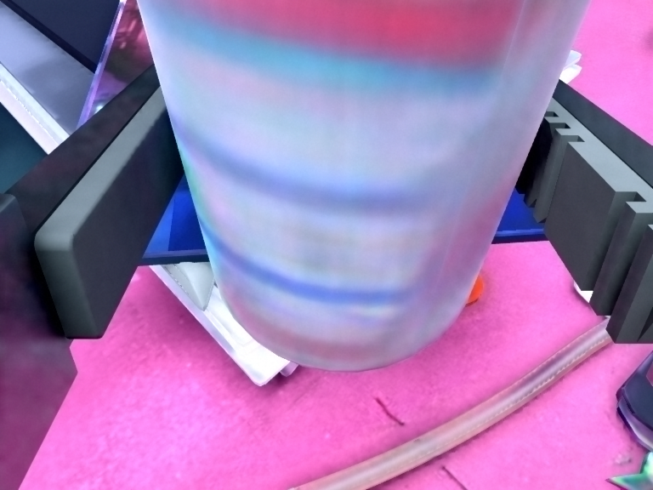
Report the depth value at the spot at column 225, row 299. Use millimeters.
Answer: 91 millimetres
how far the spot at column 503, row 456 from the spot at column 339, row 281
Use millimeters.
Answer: 162 millimetres
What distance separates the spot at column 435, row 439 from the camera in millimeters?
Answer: 191 millimetres
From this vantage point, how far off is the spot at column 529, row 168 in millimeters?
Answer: 73 millimetres
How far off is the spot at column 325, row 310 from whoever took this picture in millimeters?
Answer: 73 millimetres
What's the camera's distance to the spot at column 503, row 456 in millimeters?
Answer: 196 millimetres
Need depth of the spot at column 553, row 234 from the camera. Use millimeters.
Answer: 64 millimetres
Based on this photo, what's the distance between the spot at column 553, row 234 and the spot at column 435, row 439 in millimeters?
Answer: 146 millimetres
